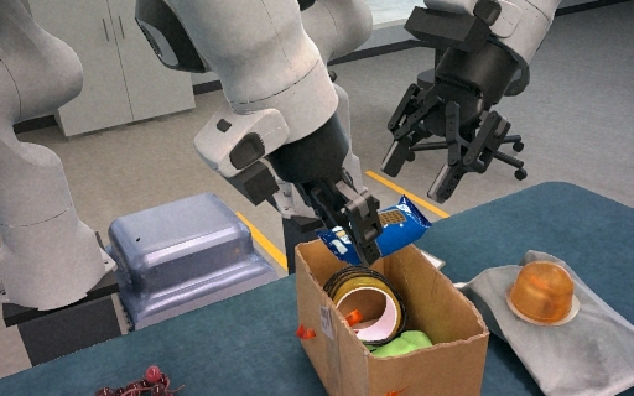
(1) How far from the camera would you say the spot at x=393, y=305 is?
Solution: 74.7 cm
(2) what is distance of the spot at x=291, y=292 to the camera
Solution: 92.6 cm
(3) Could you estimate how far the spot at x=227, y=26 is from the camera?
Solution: 43.5 cm
